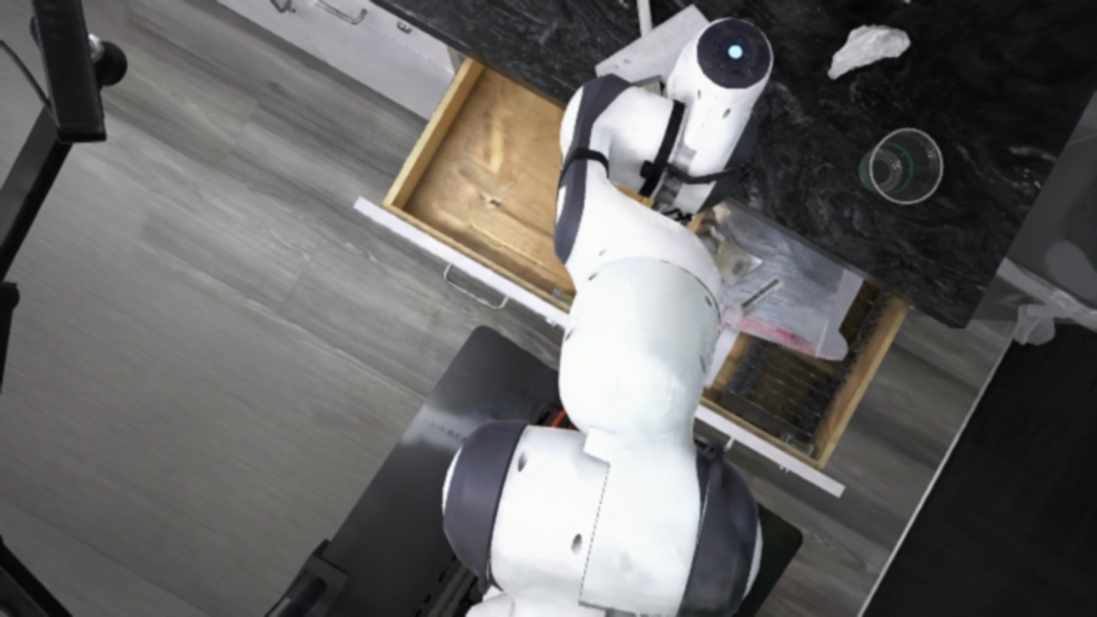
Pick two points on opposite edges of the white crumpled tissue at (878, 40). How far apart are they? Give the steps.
Real size ~ 10.2 cm
Endpoints: (832, 57), (905, 31)
Size in pixels = sqrt((905 - 832)**2 + (57 - 31)**2) = 77 px
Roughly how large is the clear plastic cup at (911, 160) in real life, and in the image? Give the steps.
Real size ~ 9.8 cm
Endpoints: (880, 192), (932, 140)
Size in pixels = sqrt((932 - 880)**2 + (192 - 140)**2) = 74 px
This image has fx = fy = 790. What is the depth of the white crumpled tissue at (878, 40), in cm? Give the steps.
Distance from the camera = focal length * real size / size in pixels = 790 * 10.2 / 77 = 104.6 cm
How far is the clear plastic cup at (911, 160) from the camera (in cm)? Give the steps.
Distance from the camera = focal length * real size / size in pixels = 790 * 9.8 / 74 = 104.6 cm
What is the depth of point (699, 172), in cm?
74.2
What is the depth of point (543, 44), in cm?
110.2
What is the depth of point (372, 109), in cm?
196.4
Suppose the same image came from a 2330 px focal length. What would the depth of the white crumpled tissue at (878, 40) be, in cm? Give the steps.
Distance from the camera = focal length * real size / size in pixels = 2330 * 10.2 / 77 = 308.6 cm
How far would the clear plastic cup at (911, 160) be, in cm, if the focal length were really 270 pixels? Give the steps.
Distance from the camera = focal length * real size / size in pixels = 270 * 9.8 / 74 = 35.8 cm
